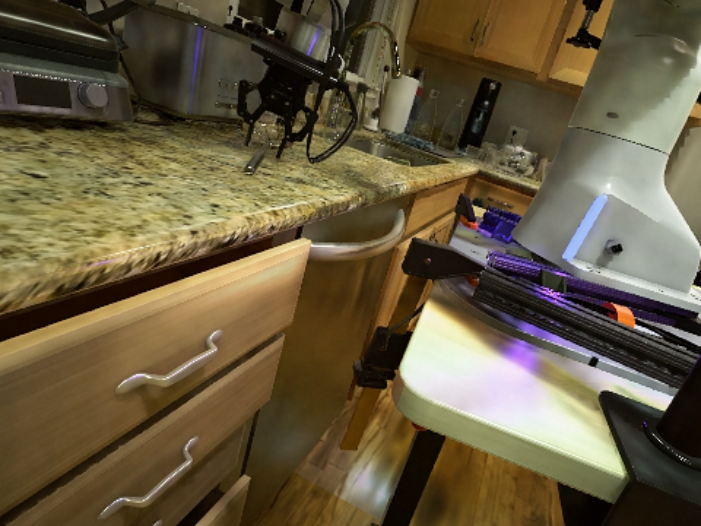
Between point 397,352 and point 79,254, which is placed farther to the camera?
point 397,352

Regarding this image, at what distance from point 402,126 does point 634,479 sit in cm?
224.3

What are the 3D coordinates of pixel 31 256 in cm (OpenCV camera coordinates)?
(-20.9, -0.4, 31.6)

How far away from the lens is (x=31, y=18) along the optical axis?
582 millimetres

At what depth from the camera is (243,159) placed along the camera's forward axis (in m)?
0.767

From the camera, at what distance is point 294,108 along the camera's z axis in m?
0.780

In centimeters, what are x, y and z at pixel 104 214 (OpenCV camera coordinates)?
(-21.3, -4.3, 41.0)

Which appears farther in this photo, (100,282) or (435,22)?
(435,22)

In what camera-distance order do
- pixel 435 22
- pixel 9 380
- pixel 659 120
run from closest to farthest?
pixel 9 380 → pixel 659 120 → pixel 435 22

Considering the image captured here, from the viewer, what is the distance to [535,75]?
6.937ft

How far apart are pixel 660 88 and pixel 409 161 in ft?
5.462

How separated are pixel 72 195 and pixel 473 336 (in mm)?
380

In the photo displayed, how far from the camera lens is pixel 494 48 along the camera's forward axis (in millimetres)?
2157

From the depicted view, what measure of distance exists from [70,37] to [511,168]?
1.960 meters

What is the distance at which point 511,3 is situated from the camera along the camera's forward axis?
2082 millimetres

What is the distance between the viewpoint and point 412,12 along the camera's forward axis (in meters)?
2.291

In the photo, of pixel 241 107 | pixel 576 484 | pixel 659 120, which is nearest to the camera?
pixel 576 484

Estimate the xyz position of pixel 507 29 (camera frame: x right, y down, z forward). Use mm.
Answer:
(783, -1157, 2116)

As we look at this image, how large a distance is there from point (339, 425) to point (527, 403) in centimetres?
136.2

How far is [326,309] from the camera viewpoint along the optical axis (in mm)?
931

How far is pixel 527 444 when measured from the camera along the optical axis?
0.226m

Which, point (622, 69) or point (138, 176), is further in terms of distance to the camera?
point (138, 176)

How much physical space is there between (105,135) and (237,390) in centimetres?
41.0
